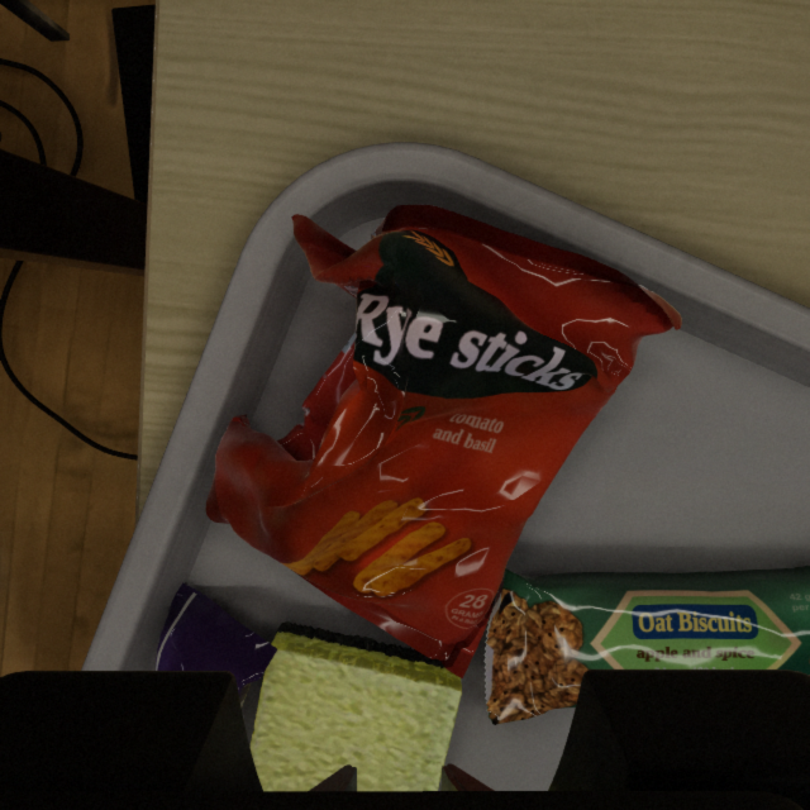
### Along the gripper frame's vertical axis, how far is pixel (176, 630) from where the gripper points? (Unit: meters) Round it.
0.02 meters down.

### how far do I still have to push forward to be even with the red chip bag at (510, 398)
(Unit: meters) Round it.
About 0.06 meters.

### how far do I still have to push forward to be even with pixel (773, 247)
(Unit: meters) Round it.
About 0.11 meters.

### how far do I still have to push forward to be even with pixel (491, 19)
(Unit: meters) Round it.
About 0.13 meters.

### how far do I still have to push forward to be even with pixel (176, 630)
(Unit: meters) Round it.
About 0.08 meters.

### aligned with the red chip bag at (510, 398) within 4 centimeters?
No.

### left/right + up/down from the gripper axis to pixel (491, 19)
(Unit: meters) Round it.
0.03 meters right, 0.18 meters up.

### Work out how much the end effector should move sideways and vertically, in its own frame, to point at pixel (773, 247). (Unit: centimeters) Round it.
13 centimeters right, 11 centimeters up.

